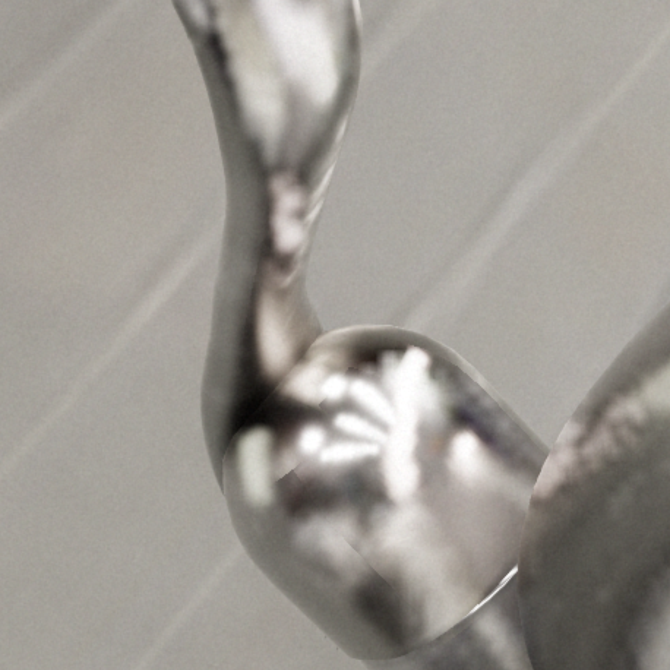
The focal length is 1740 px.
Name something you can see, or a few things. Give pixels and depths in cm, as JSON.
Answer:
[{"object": "tap handle", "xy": [408, 508], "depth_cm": 22.8}]

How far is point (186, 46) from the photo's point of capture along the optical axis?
0.373 m

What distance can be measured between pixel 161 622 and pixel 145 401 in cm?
4.6

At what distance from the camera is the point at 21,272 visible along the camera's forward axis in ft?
1.155

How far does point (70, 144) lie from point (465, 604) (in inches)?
6.48

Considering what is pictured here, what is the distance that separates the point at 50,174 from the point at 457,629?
0.161 meters

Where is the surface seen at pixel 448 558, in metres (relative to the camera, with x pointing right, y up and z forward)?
(0.015, -0.030, 0.230)

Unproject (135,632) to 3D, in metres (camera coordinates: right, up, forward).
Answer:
(-0.041, -0.061, 0.354)

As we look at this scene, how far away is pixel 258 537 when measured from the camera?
237mm

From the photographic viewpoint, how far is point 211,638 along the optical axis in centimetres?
36.1

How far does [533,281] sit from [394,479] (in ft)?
0.603

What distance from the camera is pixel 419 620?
0.764ft

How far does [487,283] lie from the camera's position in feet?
1.309

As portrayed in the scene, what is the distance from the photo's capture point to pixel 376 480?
0.227 meters

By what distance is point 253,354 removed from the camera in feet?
0.739
